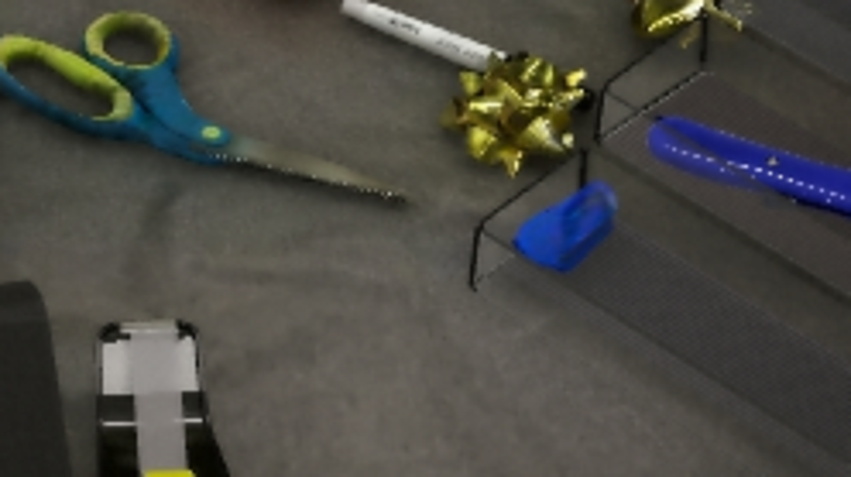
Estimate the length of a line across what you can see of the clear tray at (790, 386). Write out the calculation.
Physical size ≈ 14.1 cm
Edge pixels: (494, 212), (820, 212)
Size in the image = 820 − 494 = 326 px
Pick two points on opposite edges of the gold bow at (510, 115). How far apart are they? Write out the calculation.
Physical size ≈ 5.4 cm
Edge pixels: (495, 164), (530, 55)
Size in the image = √((530 − 495)² + (164 − 55)²) = 114 px
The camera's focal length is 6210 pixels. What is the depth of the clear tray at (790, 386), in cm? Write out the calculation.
Depth = focal length × physical size ÷ size in the image = 6210 × 14.1 ÷ 326 = 268.6 cm
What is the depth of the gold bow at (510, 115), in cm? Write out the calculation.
Depth = focal length × physical size ÷ size in the image = 6210 × 5.4 ÷ 114 = 294.2 cm
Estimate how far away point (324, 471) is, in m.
2.619
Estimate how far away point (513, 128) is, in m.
2.782
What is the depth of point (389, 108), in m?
2.810
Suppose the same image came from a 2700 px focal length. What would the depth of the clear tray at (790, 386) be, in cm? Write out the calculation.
Depth = focal length × physical size ÷ size in the image = 2700 × 14.1 ÷ 326 = 116.8 cm
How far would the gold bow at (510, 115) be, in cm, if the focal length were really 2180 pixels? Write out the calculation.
Depth = focal length × physical size ÷ size in the image = 2180 × 5.4 ÷ 114 = 103.3 cm
